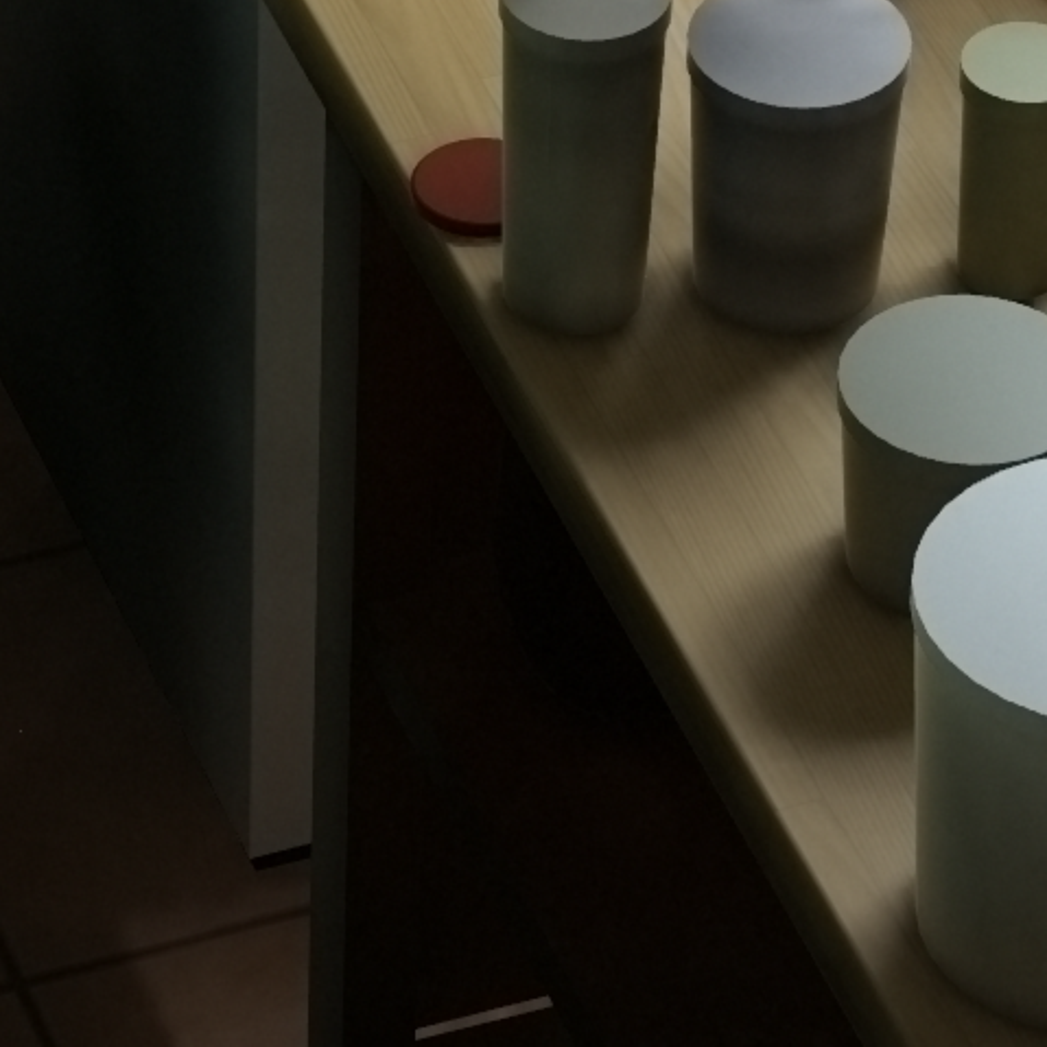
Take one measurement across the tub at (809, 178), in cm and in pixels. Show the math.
True size ≈ 10.0 cm
Opposite edges: (691, 153), (896, 153)
Size in pixels = 896 − 691 = 205 px
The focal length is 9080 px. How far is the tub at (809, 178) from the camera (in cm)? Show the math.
Distance from the camera = focal length × true size / size in pixels = 9080 × 10.0 / 205 = 442.9 cm
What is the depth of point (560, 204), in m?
4.416
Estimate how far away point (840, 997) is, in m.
4.170
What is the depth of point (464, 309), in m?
4.510
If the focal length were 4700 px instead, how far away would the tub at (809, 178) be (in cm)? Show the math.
Distance from the camera = focal length × true size / size in pixels = 4700 × 10.0 / 205 = 229.3 cm
